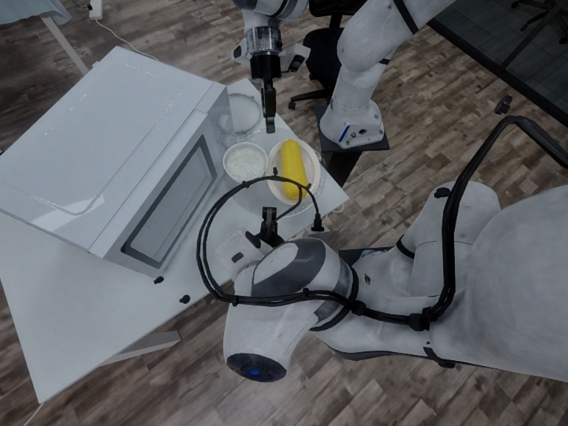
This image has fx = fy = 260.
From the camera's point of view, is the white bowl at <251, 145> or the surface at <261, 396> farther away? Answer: The surface at <261, 396>.
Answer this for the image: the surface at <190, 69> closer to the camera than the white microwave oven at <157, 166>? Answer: No.
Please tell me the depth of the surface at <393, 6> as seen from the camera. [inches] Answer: 19 in.
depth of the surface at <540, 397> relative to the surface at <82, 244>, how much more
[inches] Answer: 33 in.
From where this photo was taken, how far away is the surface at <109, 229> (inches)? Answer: 18 in.
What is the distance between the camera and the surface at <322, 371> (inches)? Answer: 50 in.
